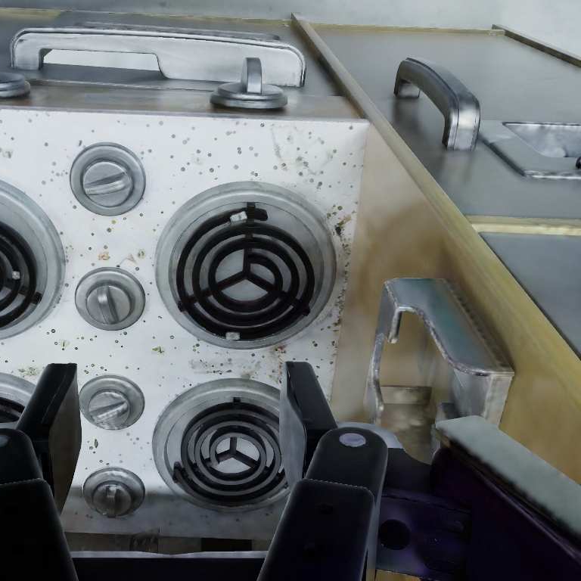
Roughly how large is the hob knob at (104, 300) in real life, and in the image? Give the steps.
Actual size ≈ 3.4 cm
Edge pixels: (89, 293), (129, 313)
Size in pixels = √((129 - 89)² + (313 - 293)²) = 45 px
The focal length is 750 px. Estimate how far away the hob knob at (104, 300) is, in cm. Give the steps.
Depth = focal length × actual size / size in pixels = 750 × 3.4 / 45 = 56.7 cm
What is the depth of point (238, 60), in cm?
62.1
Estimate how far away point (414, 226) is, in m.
0.396
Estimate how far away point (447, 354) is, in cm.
27.3
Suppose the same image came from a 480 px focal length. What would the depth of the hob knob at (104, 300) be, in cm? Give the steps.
Depth = focal length × actual size / size in pixels = 480 × 3.4 / 45 = 36.3 cm
